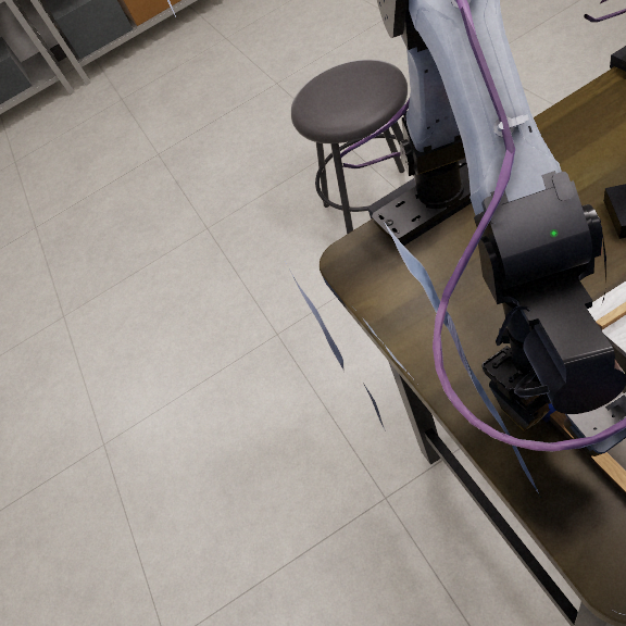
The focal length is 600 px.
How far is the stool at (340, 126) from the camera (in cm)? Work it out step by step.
Actual span ~ 39.7 cm
Edges: (317, 192), (364, 59)
Apparent span = sqrt((364 - 317)**2 + (192 - 59)**2) = 141 px
Depth = focal length * actual span / apparent span = 600 * 39.7 / 141 = 168.9 cm
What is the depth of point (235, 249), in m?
2.07
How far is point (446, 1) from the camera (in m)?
0.45
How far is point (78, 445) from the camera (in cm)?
177.8
